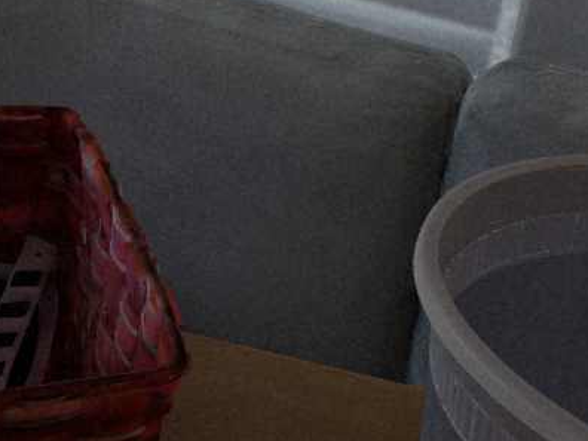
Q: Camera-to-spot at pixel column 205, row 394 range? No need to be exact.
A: About 0.4 m.
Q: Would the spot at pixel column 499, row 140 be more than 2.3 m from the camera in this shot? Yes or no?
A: No.
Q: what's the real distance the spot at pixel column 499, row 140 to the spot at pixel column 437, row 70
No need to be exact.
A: About 0.1 m.
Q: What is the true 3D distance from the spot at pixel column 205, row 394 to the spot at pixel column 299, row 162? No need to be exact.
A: About 0.9 m.
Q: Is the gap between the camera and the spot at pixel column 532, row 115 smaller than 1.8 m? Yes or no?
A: Yes.
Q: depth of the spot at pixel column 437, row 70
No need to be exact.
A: About 1.2 m.
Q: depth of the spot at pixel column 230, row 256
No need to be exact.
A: About 1.3 m.
